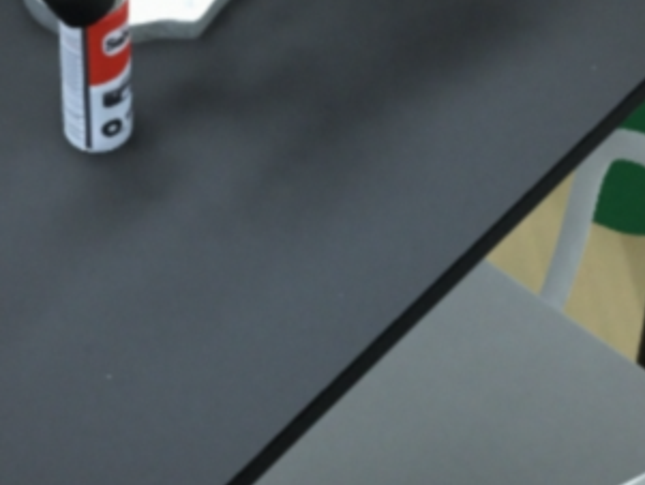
How far apart are point (1, 54) and point (339, 121) in real space, point to point? Use a full sentence.
The vector from point (1, 54) to point (339, 121) has a length of 0.28 metres.
What is the distance between the camera and point (440, 39)? Use a full sentence.
Seen from the camera, point (440, 39) lies at a depth of 2.10 metres.
With point (204, 449) as zero, what's the depth of point (1, 54)? Use a full sentence.
With point (204, 449) set to zero depth, point (1, 54) sits at 0.28 metres.
If I'm looking through this camera, how far away is point (31, 142)? Tell me briefly.
Judging by eye, point (31, 142) is 2.00 metres from the camera.
camera to point (48, 262) distance pls
Tell me briefly.
The camera is separated from point (48, 262) by 1.91 metres.
How far does point (429, 151) lie from the point of view of this shot? Use a full sentence.
The distance from the camera to point (429, 151) comes out to 2.01 metres.
Work out how far point (339, 121) is from the camera's viewpoint. Tell me briefly.
The image puts point (339, 121) at a depth of 2.03 metres.
Give the 3D distance separating point (204, 449) and point (440, 39). Tell me briefly.
The Euclidean distance from point (204, 449) to point (440, 39) measures 0.47 metres.
